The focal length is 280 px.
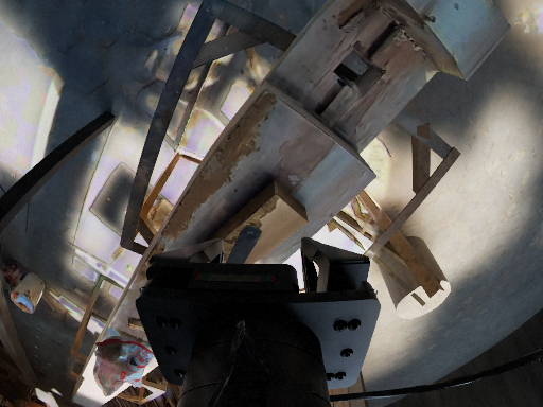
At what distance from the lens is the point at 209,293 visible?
0.107m

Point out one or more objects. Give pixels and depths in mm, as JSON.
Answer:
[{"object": "wooden block", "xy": [280, 220], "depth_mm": 332}]

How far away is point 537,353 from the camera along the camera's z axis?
8.1cm

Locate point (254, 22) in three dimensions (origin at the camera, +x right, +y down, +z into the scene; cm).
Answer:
(-2.5, -25.9, 34.5)

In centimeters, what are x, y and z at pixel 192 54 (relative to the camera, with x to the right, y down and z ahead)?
(-11.7, -22.1, 36.6)

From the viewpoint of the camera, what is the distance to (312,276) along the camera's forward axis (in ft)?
0.604

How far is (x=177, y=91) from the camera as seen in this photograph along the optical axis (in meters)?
0.396

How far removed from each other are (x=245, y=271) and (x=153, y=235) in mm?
507

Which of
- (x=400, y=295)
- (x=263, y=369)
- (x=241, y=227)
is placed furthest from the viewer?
(x=400, y=295)

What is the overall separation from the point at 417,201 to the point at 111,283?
5.173 ft

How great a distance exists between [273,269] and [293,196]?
23.3 cm

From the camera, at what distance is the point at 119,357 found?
1.693 feet

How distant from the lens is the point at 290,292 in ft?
0.350

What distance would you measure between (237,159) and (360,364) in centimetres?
25.3

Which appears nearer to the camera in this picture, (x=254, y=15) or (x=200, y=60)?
(x=254, y=15)

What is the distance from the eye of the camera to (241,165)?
0.323 metres

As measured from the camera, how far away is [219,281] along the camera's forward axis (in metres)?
0.111

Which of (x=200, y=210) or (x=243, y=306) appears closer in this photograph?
(x=243, y=306)
